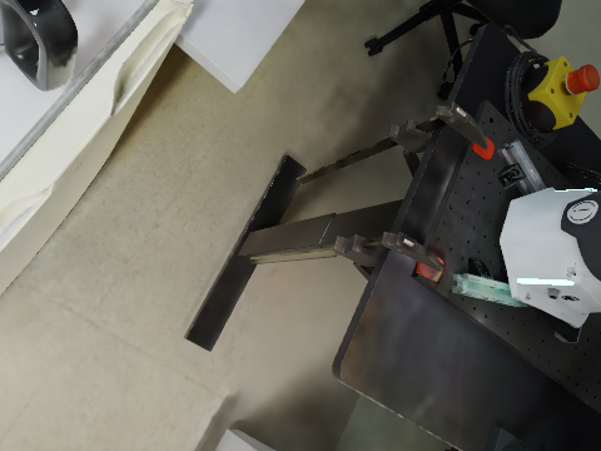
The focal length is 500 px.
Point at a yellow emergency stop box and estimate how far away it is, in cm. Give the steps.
Position in the image: (551, 104)
Edges: (550, 60), (571, 123)
Size in the image = sqrt((571 - 550)**2 + (123 - 60)**2) = 66 px
Physical size ~ 10.6 cm
Distance from the camera = focal length * physical size / size in the image = 500 * 10.6 / 66 = 80.3 cm
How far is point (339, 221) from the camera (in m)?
0.993
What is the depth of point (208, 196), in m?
1.460
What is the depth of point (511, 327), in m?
0.728
